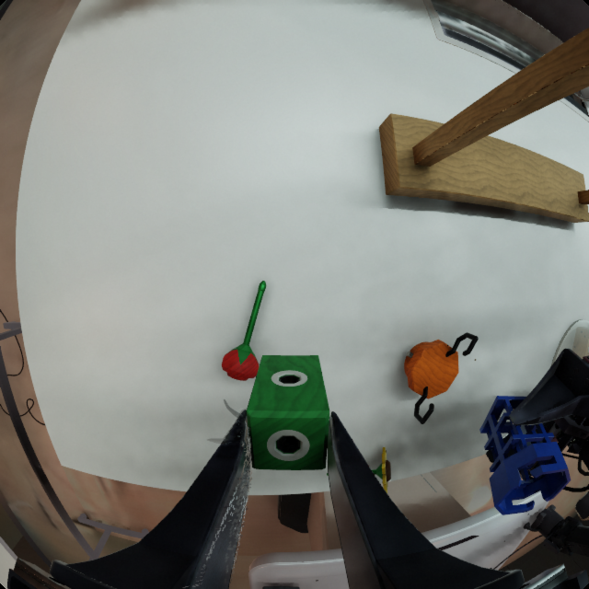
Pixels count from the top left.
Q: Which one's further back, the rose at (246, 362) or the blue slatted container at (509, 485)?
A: rose
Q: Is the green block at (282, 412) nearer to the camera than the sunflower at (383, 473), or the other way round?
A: green block
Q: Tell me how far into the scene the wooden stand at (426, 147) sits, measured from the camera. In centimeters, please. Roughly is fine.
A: 18
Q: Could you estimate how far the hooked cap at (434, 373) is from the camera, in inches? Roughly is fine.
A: 9
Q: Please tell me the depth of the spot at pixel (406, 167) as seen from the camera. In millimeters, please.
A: 206
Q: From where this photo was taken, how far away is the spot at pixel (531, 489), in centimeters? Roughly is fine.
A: 12
